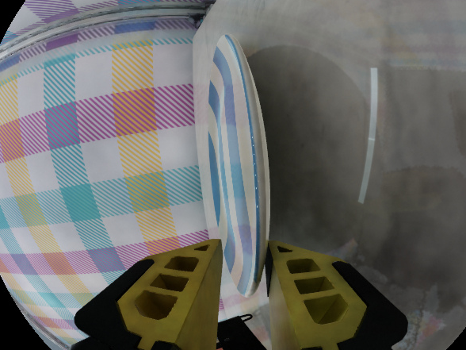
### You're looking through the wrist camera. How would you move to aim straight at the point at <234, 188>? Roughly is fine.
1 cm left and 0 cm up should do it.

### how far left right up down to get on the point at <161, 105>
Roughly is fine.
17 cm left and 5 cm up to line up with the point at <161, 105>.

### left or right for the point at <177, 136>
left

### The striped plate at <238, 194> — depth? Roughly is fine.
Its depth is about 12 cm.

### Is the gripper going to be short of the point at <177, 136> even after moving 20 cm in the direction it points? Write 1 for yes and 0 for no.
1

